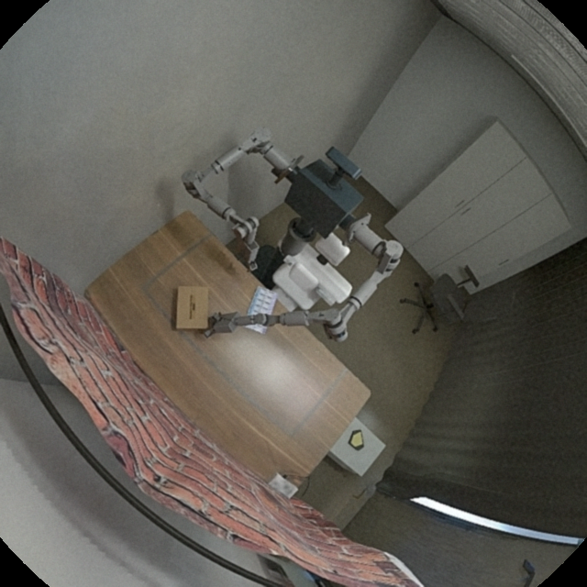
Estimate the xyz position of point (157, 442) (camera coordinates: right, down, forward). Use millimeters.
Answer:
(-349, 381, 535)

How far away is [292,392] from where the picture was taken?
1.235 meters

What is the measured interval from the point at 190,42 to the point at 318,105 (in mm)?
1234

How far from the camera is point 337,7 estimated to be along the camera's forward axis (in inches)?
28.48

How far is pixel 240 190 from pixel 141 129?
106.4 cm

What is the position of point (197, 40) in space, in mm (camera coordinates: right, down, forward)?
(-319, -840, 542)

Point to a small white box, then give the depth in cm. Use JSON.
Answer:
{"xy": [275, 481], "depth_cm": 101.0}

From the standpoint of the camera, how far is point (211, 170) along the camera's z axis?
0.934 m

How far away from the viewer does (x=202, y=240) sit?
1.349 m

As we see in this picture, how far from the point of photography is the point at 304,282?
1.567m

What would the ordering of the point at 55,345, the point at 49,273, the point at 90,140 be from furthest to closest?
the point at 49,273 → the point at 90,140 → the point at 55,345

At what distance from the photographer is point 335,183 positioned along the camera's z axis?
102.1cm

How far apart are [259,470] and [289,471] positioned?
0.498 ft

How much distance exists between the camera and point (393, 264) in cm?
100.8

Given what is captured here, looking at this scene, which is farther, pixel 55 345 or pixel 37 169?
pixel 37 169

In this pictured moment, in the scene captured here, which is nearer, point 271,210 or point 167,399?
point 167,399

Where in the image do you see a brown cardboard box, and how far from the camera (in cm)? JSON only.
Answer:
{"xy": [197, 305], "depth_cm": 116.2}

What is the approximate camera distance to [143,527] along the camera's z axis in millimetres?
832

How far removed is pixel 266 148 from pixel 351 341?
1.885 meters
